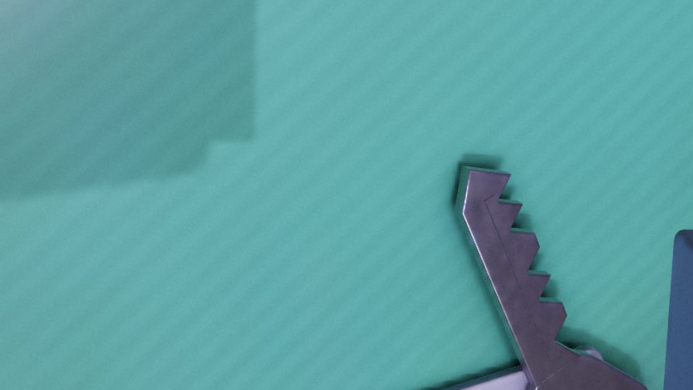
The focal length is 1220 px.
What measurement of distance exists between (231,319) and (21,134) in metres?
0.036

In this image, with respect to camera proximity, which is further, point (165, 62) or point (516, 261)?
point (516, 261)

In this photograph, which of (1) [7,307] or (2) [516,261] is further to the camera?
(2) [516,261]

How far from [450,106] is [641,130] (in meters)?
0.032

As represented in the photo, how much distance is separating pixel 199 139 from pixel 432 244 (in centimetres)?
3.6

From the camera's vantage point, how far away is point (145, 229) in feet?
0.475

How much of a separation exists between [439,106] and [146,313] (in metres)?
0.045

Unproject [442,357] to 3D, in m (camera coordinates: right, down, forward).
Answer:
(0.013, 0.022, 0.168)

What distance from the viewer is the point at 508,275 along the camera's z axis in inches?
6.44

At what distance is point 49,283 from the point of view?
14.2cm

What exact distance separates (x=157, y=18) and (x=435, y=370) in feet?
0.208

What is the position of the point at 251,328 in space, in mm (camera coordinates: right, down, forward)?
(-12, 17, 154)

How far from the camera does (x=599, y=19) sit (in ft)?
0.533

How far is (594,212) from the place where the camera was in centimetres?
17.2

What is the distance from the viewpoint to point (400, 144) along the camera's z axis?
156 mm

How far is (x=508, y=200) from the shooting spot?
0.162 m

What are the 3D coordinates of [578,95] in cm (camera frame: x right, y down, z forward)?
(3.2, -1.4, 16.5)

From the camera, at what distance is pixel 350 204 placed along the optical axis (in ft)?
0.509

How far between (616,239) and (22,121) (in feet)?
0.282

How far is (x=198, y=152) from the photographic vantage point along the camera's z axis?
0.145 metres
